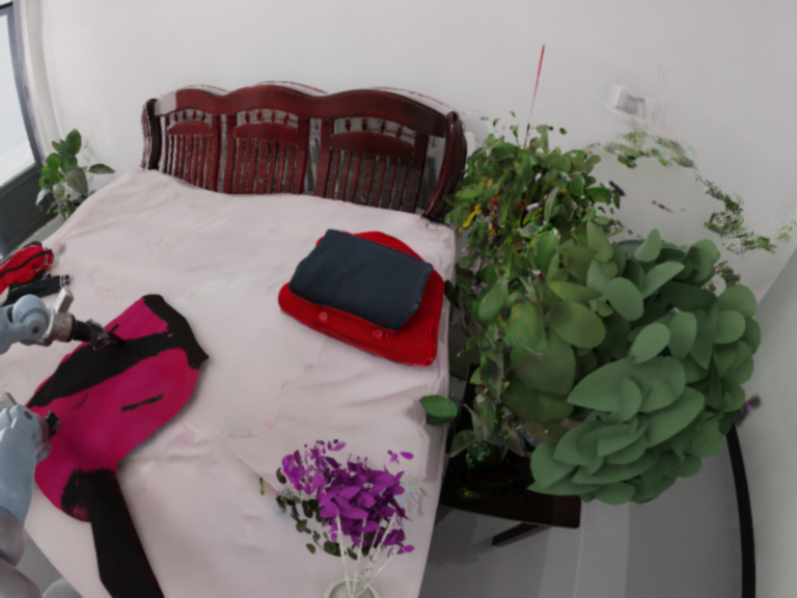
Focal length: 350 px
Figure out the length of the folded dark grey garment.
a. 290 millimeters
b. 140 millimeters
=> a
Could you estimate how far the purple flowers seen at (x=332, y=507) is from the camera?
a. 362 millimeters
b. 215 millimeters
=> a
From the camera's point of view, which is nearer: the potted plant seen at (x=77, y=183) or the folded dark grey garment?
a. the folded dark grey garment
b. the potted plant
=> a
